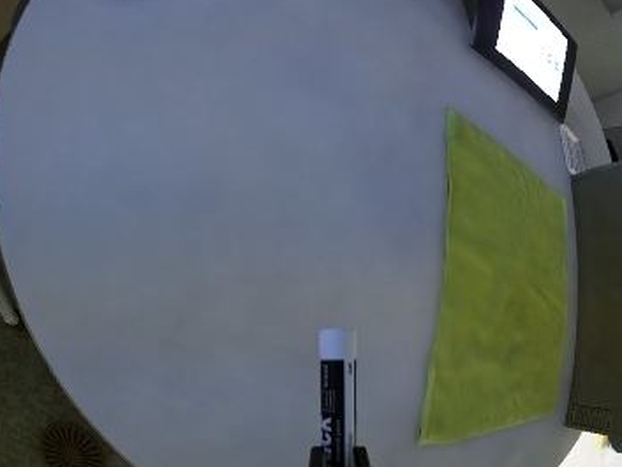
distance from the black tablet console @ (527, 57) to the spot at pixel (134, 420) is roughly six hundred eighty-eight millimetres
In the real scene, the yellow green cloth @ (517, 362) and the spot at pixel (402, 325) are separated by one hundred ninety-three millimetres, point to point.
The black tablet console @ (527, 57) appears at a camera distance of four hundred four millimetres.
In camera coordinates, the yellow green cloth @ (517, 362) has a depth of three hundred five millimetres.
The camera is separated from the spot at pixel (170, 430) by one hundred sixty-nine millimetres.
Checking the spot at pixel (44, 131) against the spot at pixel (402, 325), the farther from the camera turns out to be the spot at pixel (402, 325).
The picture puts the spot at pixel (457, 388) at a depth of two hundred sixty-one millimetres.
The distance from the camera to the spot at pixel (360, 379) is two hundred twenty-eight millimetres.
